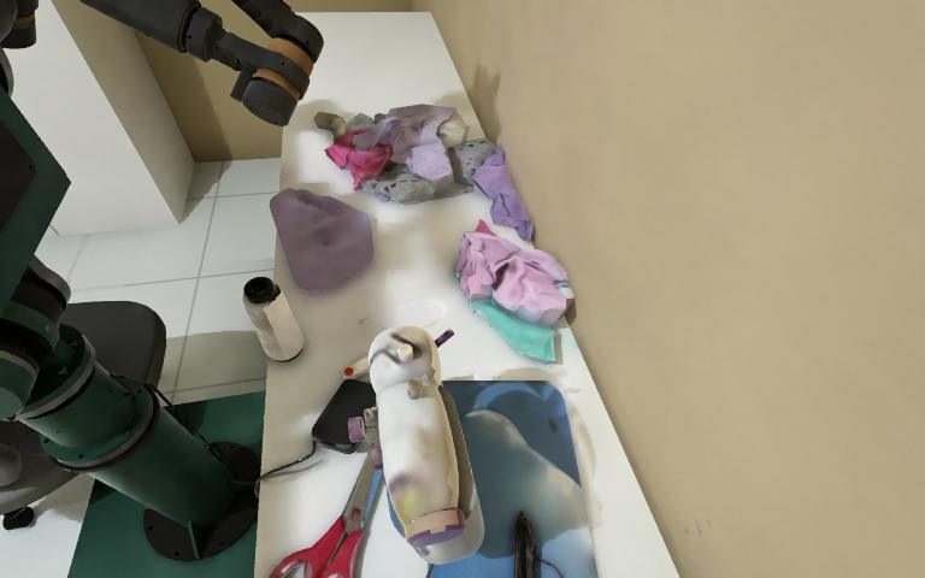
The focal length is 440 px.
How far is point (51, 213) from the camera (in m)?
0.50
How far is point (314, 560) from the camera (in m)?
0.46
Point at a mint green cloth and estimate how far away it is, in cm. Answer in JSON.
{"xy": [536, 337], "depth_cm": 64.8}
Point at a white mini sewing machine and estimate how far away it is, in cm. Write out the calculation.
Location: (406, 363)
Edge pixels: (400, 326), (438, 564)
Apparent size = √((438 - 400)² + (564 - 326)²) = 241 px
True size ≈ 21.5 cm
Depth = focal length × true size / apparent size = 440 × 21.5 / 241 = 39.3 cm
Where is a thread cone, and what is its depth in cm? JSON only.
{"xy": [269, 307], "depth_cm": 52.7}
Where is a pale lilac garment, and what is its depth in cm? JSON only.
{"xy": [430, 153], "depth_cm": 85.0}
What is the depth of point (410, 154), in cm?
85.5
